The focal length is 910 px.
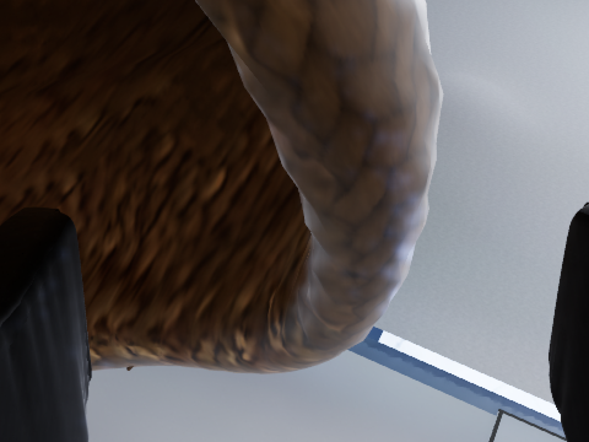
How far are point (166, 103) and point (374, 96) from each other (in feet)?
0.396

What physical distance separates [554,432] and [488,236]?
1.282 feet

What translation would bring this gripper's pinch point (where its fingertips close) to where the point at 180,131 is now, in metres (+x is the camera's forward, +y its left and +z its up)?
(0.082, 0.025, 0.027)

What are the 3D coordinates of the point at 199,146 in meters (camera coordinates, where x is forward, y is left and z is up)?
(0.172, 0.018, 0.014)

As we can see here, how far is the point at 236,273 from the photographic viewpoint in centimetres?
15.0

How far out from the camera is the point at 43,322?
7.5cm

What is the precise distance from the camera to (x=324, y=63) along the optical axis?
0.060 meters

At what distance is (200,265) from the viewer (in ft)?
0.525

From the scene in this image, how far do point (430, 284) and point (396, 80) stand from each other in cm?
142.1

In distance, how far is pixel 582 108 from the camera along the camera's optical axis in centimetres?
191.7

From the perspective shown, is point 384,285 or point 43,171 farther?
point 43,171

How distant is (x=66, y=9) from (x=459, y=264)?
1.345m

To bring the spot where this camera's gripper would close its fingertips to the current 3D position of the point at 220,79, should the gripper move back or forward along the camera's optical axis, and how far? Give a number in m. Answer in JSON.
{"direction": "forward", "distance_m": 0.078}

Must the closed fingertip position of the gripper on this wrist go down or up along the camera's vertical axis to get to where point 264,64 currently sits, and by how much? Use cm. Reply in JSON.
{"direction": "up", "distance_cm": 2.0}

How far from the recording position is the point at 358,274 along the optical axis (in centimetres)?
9.1

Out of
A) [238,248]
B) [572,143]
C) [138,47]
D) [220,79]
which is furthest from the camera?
[572,143]

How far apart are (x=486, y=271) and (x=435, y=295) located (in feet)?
0.375

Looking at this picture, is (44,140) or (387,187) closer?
(387,187)

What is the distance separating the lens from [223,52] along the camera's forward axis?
0.175 m

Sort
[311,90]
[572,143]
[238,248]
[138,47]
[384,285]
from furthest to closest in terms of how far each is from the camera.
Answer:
1. [572,143]
2. [138,47]
3. [238,248]
4. [384,285]
5. [311,90]

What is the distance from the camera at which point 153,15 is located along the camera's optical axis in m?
0.196

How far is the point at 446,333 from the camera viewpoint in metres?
1.399

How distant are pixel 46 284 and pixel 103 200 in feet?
0.374

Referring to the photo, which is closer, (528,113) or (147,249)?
(147,249)

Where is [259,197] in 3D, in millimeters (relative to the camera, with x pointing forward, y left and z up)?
(152, 6, 4)

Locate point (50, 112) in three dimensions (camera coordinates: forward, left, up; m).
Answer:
(0.204, 0.055, 0.024)

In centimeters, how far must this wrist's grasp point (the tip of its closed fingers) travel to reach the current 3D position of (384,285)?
0.7
